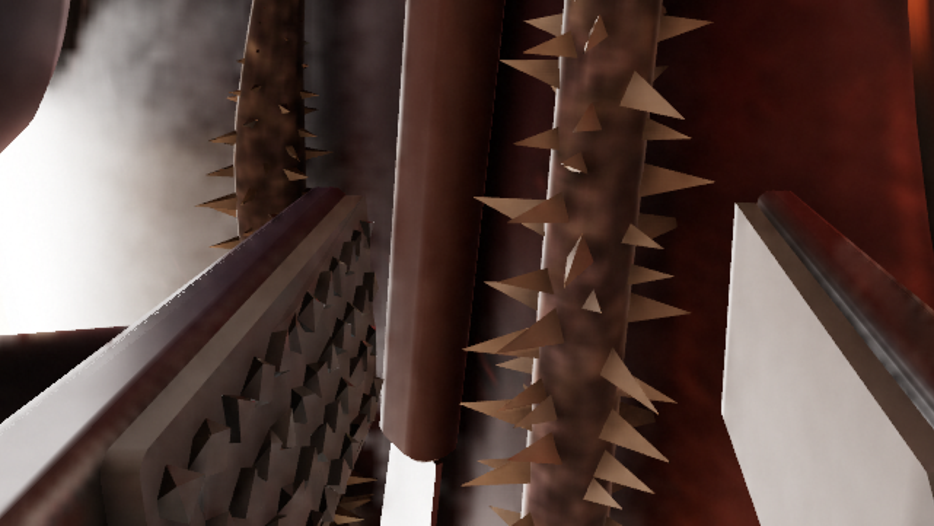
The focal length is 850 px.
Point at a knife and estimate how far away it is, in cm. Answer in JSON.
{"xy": [443, 146], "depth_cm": 13.9}
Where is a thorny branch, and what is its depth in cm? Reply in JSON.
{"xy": [257, 177], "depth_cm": 17.7}
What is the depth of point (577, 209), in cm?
10.6
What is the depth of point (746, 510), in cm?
12.0
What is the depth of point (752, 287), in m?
0.079
